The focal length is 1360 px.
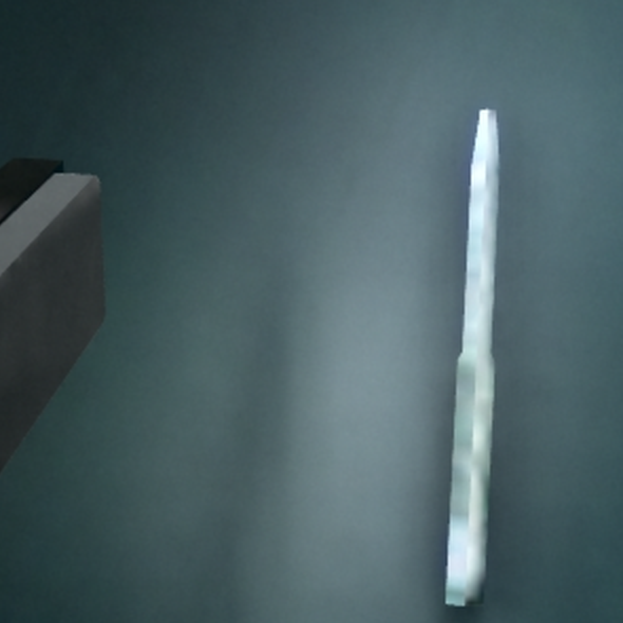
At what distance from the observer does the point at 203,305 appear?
0.191m

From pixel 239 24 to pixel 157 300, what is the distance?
0.041 m

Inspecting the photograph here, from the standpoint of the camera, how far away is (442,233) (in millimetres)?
189

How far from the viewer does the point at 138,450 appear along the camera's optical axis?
19.0cm

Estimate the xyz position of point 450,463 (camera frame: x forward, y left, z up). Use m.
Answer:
(0.186, -0.019, -0.021)

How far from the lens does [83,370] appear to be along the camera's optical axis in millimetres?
192

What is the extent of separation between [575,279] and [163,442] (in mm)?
61

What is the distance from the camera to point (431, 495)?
18.5cm

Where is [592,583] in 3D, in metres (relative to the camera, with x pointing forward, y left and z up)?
(0.182, -0.038, -0.037)

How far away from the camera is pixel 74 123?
0.196 meters

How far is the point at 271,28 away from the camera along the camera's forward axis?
195mm

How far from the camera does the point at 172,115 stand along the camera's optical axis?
0.639ft
